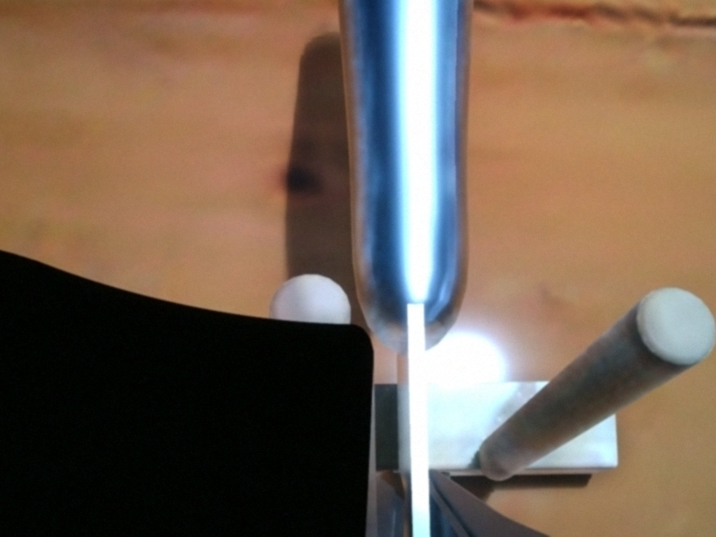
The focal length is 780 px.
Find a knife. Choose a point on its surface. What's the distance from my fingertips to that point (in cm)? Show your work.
Where the fingertips would meet: at (406, 492), depth ≈ 12.4 cm
Knife: at (426, 108), depth ≈ 10.9 cm
Ahead = object depth - fingertip depth = 10.9 - 12.4 = -1.5 cm
Right of the fingertips ≈ 0.2 cm
Down from the fingertips ≈ -5.8 cm
Straight-line distance = √(ahead² + right² + down²) = √((-1.5)² + 0.2² + (-5.8)²) = 6.0 cm
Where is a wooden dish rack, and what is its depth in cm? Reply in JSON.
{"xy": [563, 435], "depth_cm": 12.6}
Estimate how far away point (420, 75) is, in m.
0.110
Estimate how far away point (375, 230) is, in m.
0.105
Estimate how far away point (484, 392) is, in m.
0.177
